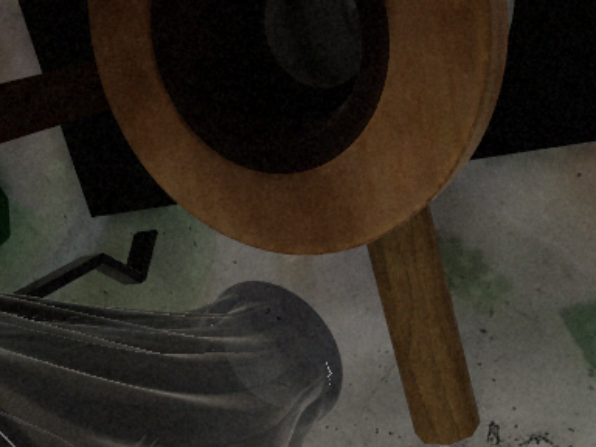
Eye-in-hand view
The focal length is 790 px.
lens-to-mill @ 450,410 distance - 22.4 cm.
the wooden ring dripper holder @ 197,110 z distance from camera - 18.7 cm.
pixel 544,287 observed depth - 25.6 cm.
